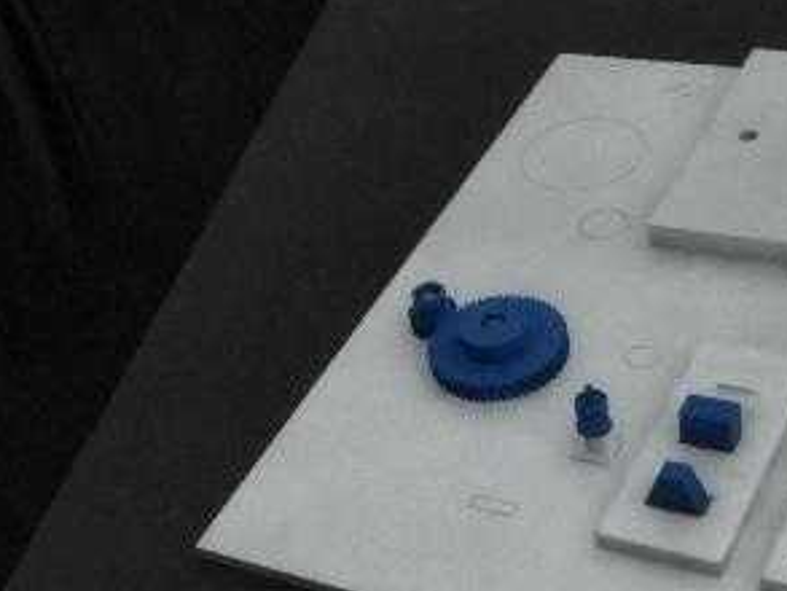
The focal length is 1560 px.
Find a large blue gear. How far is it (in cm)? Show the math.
Location: (530, 326)
Edges: (429, 363), (568, 335)
Size in the image = sqrt((568 - 429)**2 + (363 - 335)**2) = 142 px
True size ~ 6.2 cm
Distance from the camera = focal length * true size / size in the image = 1560 * 6.2 / 142 = 68.1 cm
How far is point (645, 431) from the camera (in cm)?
64.2
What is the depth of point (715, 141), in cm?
75.2
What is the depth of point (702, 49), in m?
0.852
